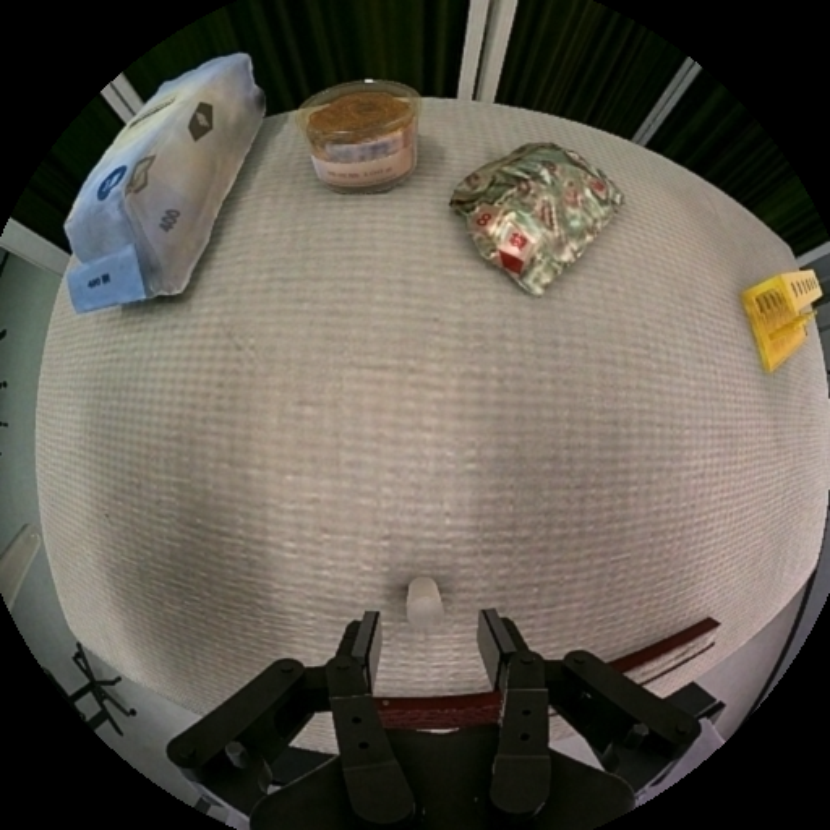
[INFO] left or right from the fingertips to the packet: right
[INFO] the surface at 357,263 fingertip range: 207 mm
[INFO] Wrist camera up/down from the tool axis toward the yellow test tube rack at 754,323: up
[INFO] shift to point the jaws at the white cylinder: 3 mm to the left and 11 mm up
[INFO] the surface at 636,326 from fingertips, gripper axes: 151 mm to the right, 165 mm up and 48 mm forward
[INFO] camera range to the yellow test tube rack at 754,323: 176 mm
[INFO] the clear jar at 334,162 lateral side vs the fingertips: left
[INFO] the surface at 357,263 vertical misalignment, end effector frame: 197 mm up
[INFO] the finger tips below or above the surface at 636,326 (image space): below
